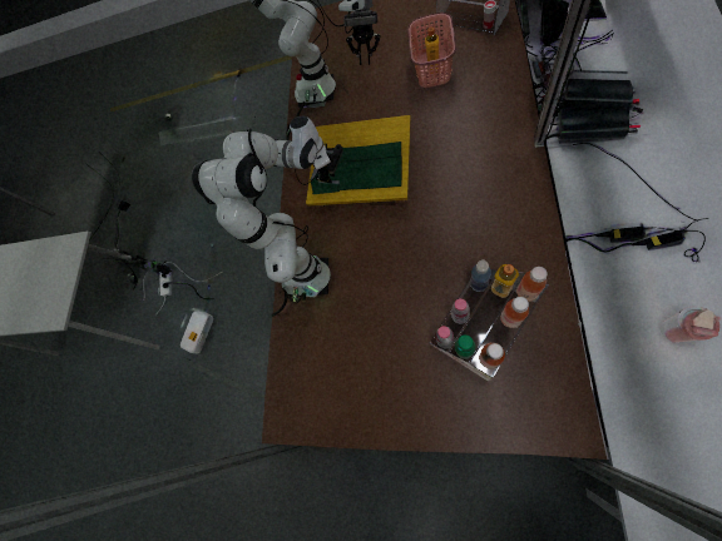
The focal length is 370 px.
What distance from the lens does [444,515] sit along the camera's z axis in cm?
182.2

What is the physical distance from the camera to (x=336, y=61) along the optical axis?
2.007 meters

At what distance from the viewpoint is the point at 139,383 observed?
246.8cm

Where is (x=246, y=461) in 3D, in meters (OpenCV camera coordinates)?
(-0.402, 0.661, 1.264)

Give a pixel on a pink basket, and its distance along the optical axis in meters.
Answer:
[446, 19], 1.701 meters

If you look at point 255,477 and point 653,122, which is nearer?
point 653,122

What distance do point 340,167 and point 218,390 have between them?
1610 millimetres

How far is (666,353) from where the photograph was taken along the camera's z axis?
122.2 cm

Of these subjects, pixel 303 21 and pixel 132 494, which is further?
pixel 303 21

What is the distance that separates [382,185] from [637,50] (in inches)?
48.47

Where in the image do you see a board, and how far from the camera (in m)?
[349,133], 1.733 m

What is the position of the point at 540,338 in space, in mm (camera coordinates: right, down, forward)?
(632, 242, 1319)

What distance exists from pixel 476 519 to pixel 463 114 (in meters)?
1.920

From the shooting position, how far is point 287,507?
6.557 feet

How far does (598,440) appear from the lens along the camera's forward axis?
1.185 metres

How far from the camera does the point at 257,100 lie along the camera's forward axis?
3088 millimetres

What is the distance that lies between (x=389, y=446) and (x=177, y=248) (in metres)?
2.243

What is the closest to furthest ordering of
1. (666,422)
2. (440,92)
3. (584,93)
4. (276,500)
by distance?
(666,422) < (584,93) < (440,92) < (276,500)

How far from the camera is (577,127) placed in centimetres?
149.7
